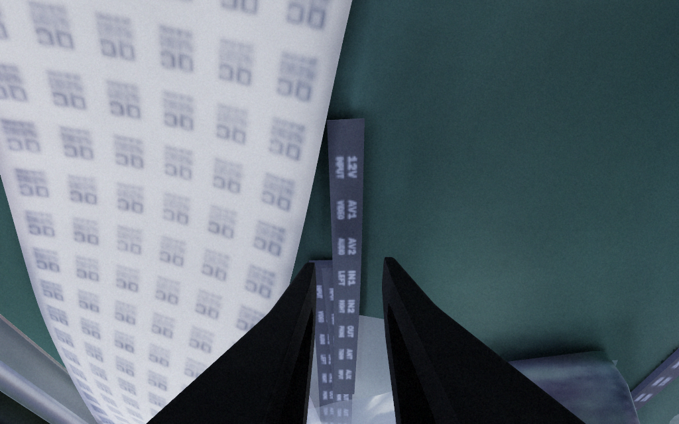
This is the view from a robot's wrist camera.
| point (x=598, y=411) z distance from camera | 5.7 inches |
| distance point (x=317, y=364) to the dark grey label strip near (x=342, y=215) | 4.1 inches |
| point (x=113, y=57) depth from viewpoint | 4.0 inches |
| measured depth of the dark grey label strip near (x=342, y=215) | 5.1 inches |
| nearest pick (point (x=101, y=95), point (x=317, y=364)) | point (x=101, y=95) |
